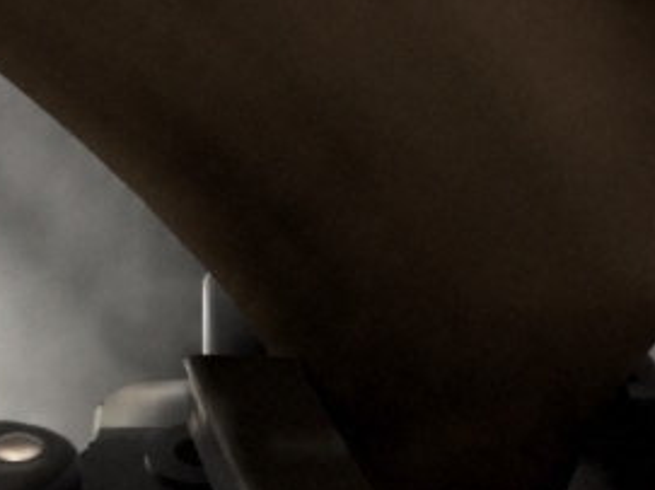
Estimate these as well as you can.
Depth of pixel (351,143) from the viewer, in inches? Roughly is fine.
Approximately 5 inches.

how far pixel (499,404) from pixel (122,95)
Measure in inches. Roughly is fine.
approx 2 inches

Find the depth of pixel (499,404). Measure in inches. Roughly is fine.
Approximately 5 inches.

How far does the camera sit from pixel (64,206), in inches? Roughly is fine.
The camera is 8 inches from pixel (64,206).

